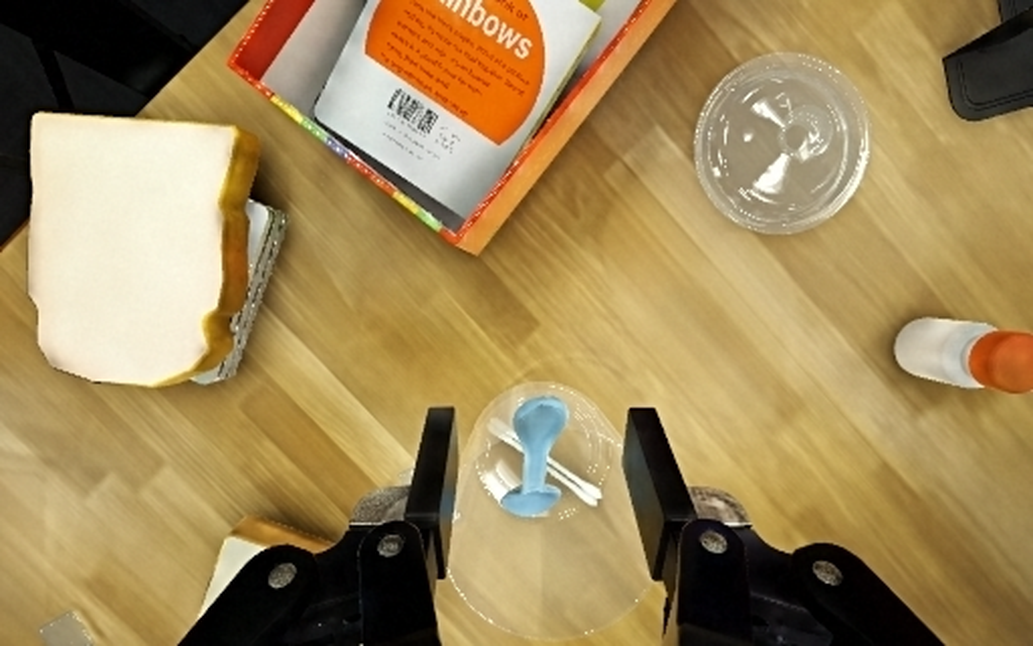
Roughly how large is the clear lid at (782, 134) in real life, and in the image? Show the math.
True size ≈ 9.3 cm
Edge pixels: (782, 52), (782, 233)
Size in pixels = 233 - 52 = 181 px
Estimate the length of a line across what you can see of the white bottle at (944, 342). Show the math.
True size ≈ 3.0 cm
Edge pixels: (935, 379), (950, 321)
Size in pixels = √((950 - 935)² + (379 - 321)²) = 60 px
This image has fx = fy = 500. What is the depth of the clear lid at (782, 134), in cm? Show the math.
Depth = focal length · true size / size in pixels = 500 · 9.3 / 181 = 25.7 cm
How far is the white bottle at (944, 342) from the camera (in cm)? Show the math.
Depth = focal length · true size / size in pixels = 500 · 3.0 / 60 = 25.0 cm
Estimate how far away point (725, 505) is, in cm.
10.8
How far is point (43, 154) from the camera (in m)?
0.245
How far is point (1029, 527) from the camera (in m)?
0.293
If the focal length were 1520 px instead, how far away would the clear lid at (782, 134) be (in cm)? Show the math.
Depth = focal length · true size / size in pixels = 1520 · 9.3 / 181 = 78.1 cm
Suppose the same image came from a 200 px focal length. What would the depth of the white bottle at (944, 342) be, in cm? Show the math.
Depth = focal length · true size / size in pixels = 200 · 3.0 / 60 = 10.0 cm
